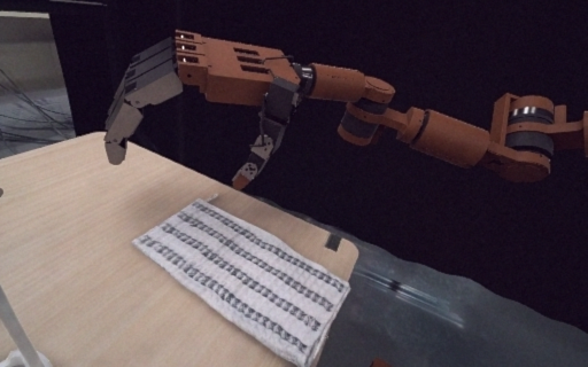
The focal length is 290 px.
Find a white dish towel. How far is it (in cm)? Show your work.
Position in the image: (221, 246)
Opposite edges: (166, 220), (328, 329)
Apparent size = √((328 - 166)² + (329 - 220)²) = 195 px
True size ≈ 27.6 cm
Distance from the camera = focal length × true size / apparent size = 290 × 27.6 / 195 = 41.0 cm
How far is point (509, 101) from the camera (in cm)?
53.7
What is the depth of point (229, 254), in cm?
40.2
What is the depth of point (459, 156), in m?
0.491
